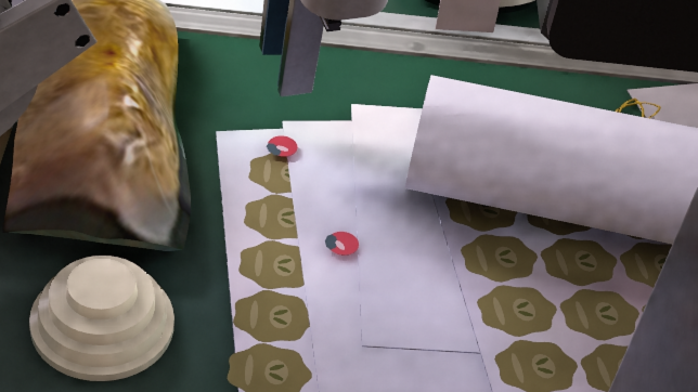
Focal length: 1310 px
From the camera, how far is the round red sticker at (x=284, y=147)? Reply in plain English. The range from the camera to the round red sticker at (x=284, y=147) is 777 mm.
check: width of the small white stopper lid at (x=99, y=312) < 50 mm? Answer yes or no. No.
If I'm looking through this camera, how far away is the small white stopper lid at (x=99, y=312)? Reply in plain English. The camera's distance to the small white stopper lid at (x=99, y=312) comes out to 648 mm.
